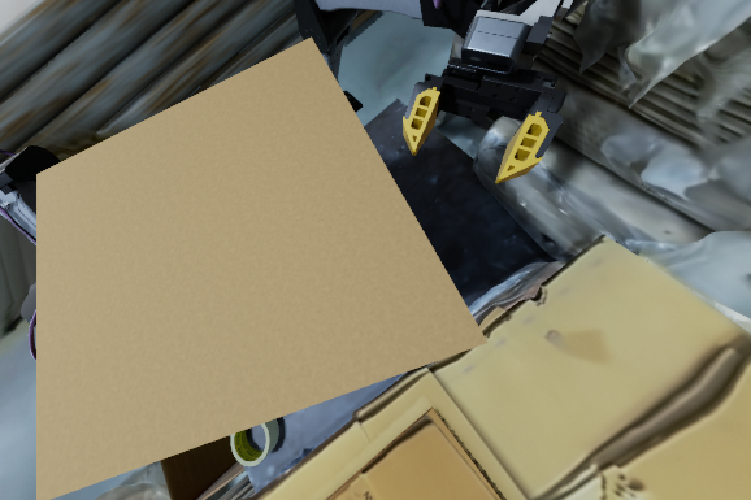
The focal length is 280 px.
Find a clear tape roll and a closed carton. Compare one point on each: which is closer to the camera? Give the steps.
Clear tape roll: pixel (255, 456), depth ≈ 61.8 cm
Closed carton: pixel (217, 299), depth ≈ 22.9 cm
Depths: 22.9 < 61.8
Closer: closed carton
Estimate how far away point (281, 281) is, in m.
0.221
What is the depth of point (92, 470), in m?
0.210
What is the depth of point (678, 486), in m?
0.347
